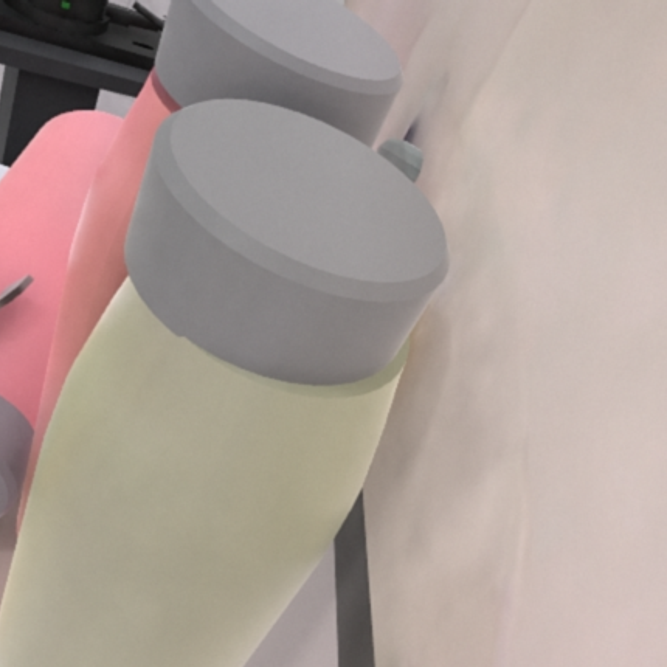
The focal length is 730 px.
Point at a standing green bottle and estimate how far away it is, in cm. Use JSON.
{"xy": [193, 506], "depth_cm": 11.7}
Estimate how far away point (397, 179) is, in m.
0.13
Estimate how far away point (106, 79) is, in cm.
48.8
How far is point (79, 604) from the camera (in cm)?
13.6
